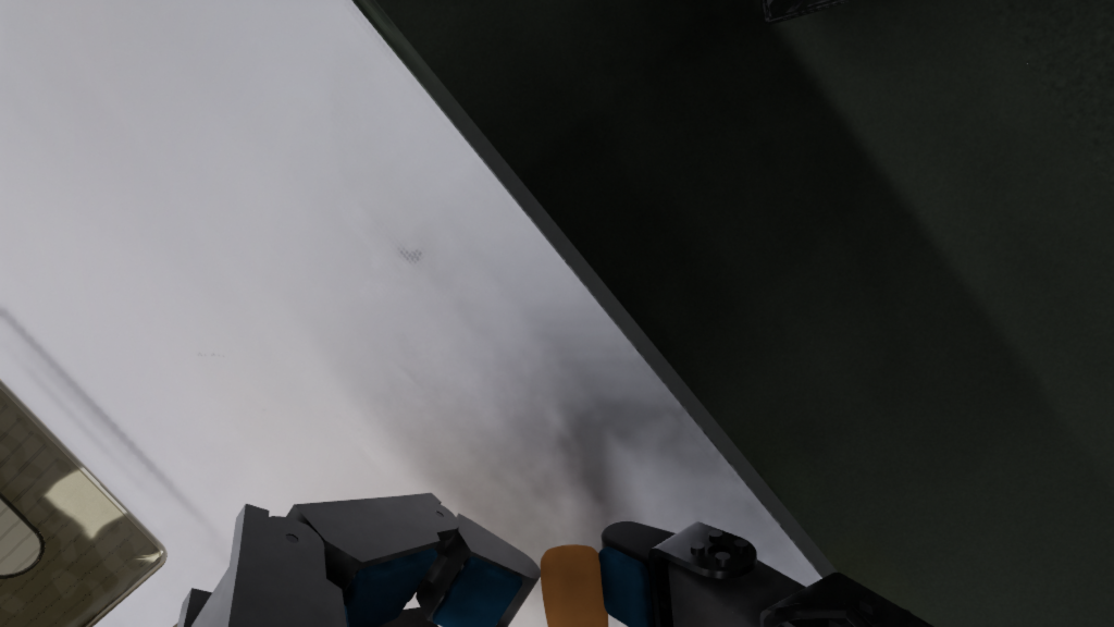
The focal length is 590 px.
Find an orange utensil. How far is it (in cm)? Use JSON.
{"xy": [581, 587], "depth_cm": 17.8}
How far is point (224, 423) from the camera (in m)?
0.255
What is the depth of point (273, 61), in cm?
21.0
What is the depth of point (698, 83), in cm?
80.2
